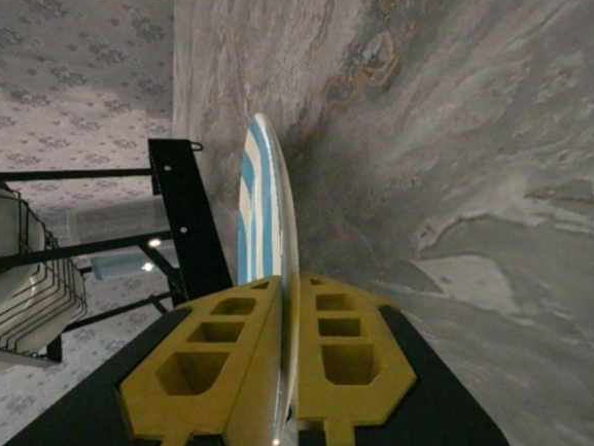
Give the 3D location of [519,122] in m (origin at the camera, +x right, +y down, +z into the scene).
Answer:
(0.066, -0.030, 0.069)

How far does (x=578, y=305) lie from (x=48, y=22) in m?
0.65

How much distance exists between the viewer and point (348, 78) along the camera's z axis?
0.400 ft

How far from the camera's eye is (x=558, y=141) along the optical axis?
0.208 feet

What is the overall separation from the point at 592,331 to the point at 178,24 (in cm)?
53.6

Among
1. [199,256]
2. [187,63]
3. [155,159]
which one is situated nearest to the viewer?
[199,256]

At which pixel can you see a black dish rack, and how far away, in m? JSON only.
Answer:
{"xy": [182, 190], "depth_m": 0.326}

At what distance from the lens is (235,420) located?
0.04 metres

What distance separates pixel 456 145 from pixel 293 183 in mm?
113

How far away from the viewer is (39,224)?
0.30 meters

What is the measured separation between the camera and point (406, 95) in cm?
9.8

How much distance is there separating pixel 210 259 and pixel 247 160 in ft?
0.47

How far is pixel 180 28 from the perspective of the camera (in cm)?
38.1

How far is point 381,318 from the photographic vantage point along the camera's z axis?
55mm

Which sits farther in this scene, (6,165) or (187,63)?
(6,165)

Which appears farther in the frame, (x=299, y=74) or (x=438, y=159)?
(x=299, y=74)

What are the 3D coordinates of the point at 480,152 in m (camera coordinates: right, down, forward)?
(0.062, -0.024, 0.079)

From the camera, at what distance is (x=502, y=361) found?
0.272 ft
